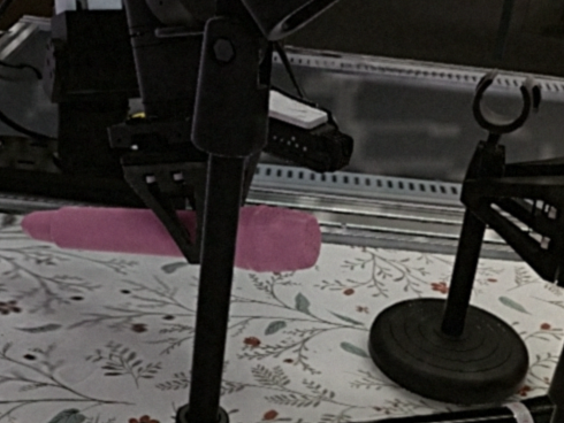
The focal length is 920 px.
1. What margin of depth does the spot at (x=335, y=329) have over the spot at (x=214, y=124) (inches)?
15.6
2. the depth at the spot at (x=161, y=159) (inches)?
23.2
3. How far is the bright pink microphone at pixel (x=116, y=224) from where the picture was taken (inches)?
25.6
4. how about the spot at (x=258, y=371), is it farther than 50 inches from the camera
no
